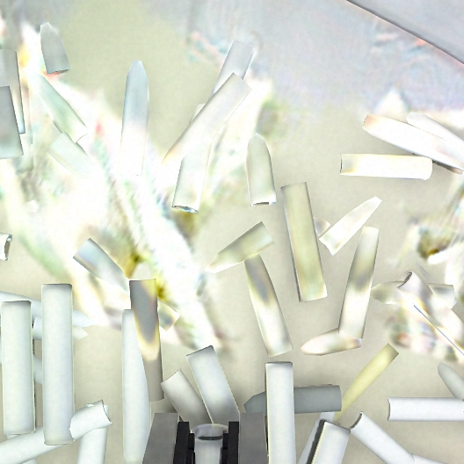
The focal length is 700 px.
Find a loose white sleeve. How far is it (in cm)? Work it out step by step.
Pixel: (14, 419)
Edges: (15, 300), (19, 434)
Size in pixels = √((19 − 15)² + (434 − 300)²) = 134 px
Real size ≈ 3.4 cm
Depth = focal length × real size ÷ size in pixels = 700 × 3.4 ÷ 134 = 17.8 cm
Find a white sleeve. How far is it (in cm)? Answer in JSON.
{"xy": [95, 448], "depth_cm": 18.1}
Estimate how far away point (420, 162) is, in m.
0.199
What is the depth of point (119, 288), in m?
0.185
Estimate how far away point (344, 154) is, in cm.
19.6
